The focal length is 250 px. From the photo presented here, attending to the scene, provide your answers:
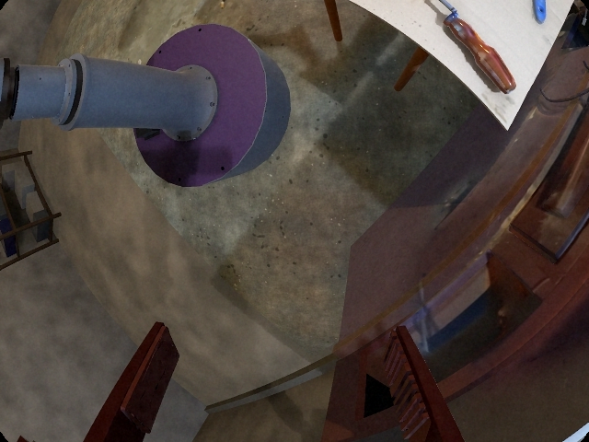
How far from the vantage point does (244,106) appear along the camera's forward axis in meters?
0.646

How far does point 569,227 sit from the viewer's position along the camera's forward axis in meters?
0.167

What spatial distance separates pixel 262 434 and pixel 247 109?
5.186 feet

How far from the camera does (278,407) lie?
1.206m

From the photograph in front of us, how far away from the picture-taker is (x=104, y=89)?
0.331m

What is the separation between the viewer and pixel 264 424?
1.132 metres

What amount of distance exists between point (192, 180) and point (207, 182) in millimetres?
59

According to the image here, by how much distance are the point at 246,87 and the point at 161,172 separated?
0.421m

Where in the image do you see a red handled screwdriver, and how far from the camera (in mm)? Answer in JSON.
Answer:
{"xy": [491, 66], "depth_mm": 177}

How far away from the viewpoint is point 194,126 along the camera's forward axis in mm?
671

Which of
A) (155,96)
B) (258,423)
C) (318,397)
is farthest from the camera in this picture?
(258,423)

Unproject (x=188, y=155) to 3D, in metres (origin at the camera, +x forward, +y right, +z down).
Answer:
(0.736, -0.343, -0.212)

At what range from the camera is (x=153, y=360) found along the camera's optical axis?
7.4 cm

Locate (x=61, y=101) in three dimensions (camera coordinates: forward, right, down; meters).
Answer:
(0.268, -0.417, -0.213)

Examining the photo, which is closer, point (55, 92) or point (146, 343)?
point (146, 343)

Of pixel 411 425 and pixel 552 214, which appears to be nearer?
pixel 411 425

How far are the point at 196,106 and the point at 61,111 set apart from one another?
15.26 inches

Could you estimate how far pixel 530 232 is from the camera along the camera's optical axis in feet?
0.761
